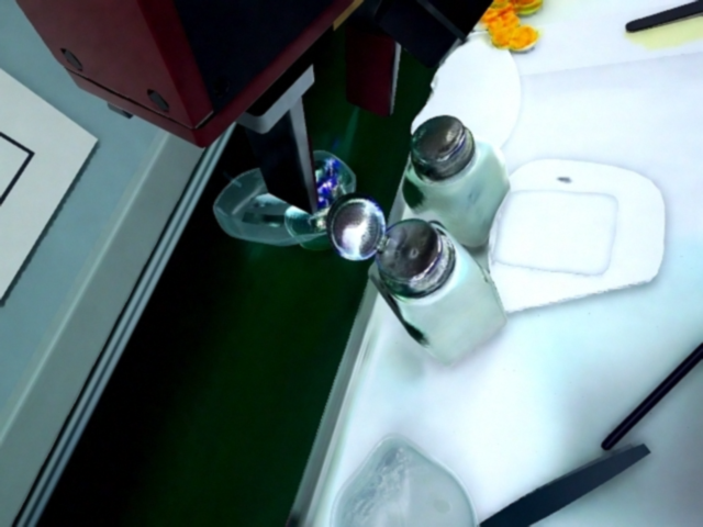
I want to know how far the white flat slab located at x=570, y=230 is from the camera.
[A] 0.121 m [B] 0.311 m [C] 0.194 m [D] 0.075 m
[B]
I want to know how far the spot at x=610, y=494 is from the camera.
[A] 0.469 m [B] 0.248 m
[B]
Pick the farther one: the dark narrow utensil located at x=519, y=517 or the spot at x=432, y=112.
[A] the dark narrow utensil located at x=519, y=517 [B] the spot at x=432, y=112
[B]
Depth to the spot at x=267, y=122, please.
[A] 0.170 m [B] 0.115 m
[B]
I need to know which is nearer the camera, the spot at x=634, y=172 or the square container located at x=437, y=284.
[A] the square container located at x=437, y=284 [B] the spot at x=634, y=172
[A]
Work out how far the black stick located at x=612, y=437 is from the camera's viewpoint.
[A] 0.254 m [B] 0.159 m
[A]
